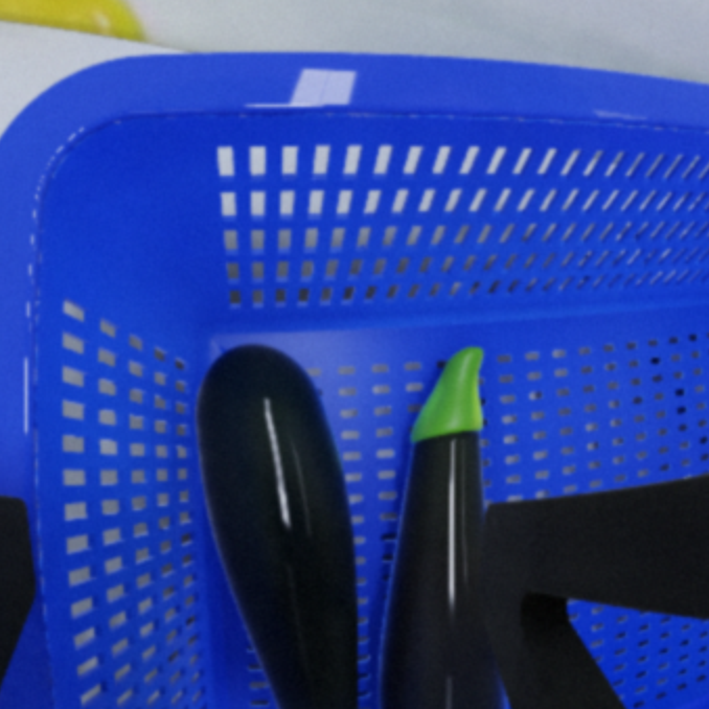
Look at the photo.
I need to know: is point (373,74) nearer the camera than the blue plastic basket seen at (141,252) is?
Answer:
yes
I need to know: is point (19,252) nearer the camera than point (203,664) is?
Answer:
yes
In this picture, how far from the camera is point (467,521), in centimetres? Number only.
Answer:
19.3
From this vantage point, how far off is point (312,567), in centimetres? Number only.
Answer:
17.1
What's the distance from my viewpoint to point (300,605), in centimetres? Number only.
Answer:
17.0
Compute the norm of the vector from point (467,521) to the blue plastic basket seen at (141,252). (Unit: centimetres) Number only.
Answer:
13.0
